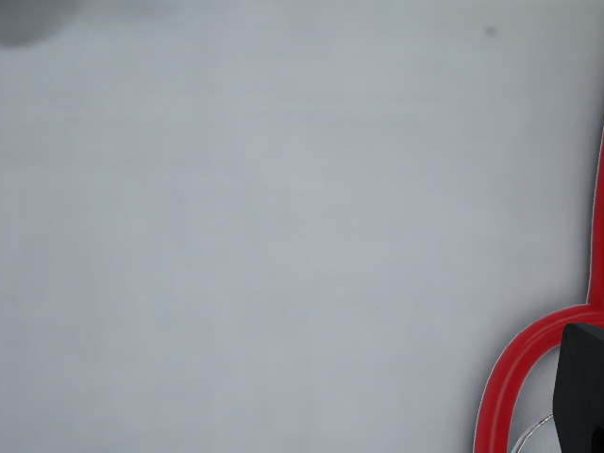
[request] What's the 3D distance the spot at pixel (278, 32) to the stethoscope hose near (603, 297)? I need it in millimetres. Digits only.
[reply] 117
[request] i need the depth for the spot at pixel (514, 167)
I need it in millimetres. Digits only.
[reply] 231
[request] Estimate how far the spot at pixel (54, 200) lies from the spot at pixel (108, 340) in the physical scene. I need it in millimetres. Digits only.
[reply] 43
